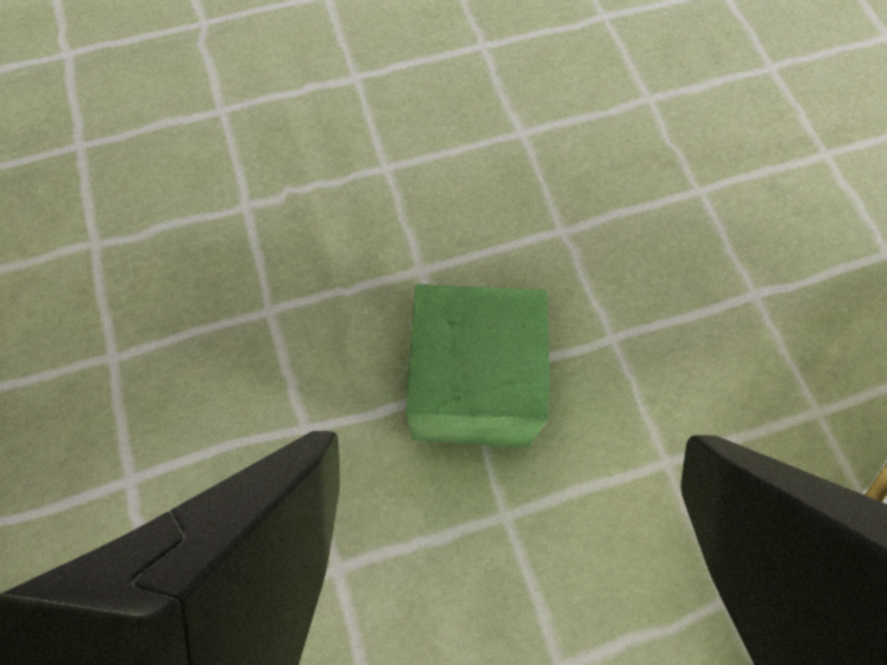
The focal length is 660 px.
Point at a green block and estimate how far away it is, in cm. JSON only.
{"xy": [463, 370], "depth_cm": 15.9}
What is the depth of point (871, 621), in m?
0.065
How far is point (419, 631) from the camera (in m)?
0.169
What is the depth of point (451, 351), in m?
0.161
